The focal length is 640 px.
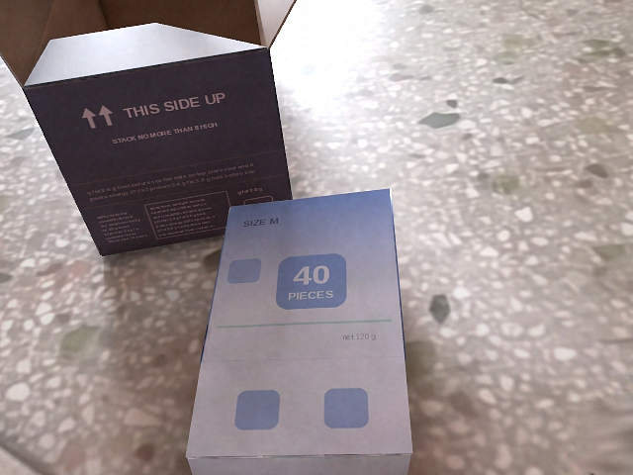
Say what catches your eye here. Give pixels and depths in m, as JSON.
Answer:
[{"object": "small blue cardboard box", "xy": [282, 327], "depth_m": 0.369}]

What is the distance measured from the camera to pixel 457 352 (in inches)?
16.41

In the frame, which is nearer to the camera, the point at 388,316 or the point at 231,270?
the point at 388,316

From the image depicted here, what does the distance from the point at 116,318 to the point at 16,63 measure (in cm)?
18.4

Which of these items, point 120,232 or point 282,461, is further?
point 120,232

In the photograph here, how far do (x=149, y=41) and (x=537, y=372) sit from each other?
336mm

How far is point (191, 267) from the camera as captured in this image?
496 millimetres

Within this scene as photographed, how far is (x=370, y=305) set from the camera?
0.374 metres

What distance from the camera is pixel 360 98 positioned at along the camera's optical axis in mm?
645

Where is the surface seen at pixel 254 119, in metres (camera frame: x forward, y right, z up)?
(0.445, -0.043, 0.082)

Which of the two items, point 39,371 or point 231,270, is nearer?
point 231,270

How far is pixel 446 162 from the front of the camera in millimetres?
558

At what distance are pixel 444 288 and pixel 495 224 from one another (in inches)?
3.09

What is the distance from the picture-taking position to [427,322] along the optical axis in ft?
1.433

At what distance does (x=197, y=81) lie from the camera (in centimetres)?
41.9

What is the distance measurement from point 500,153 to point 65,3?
388 millimetres

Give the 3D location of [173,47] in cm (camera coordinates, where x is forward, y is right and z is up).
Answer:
(42.6, -9.5, 12.6)

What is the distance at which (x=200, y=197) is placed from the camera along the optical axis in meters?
0.485
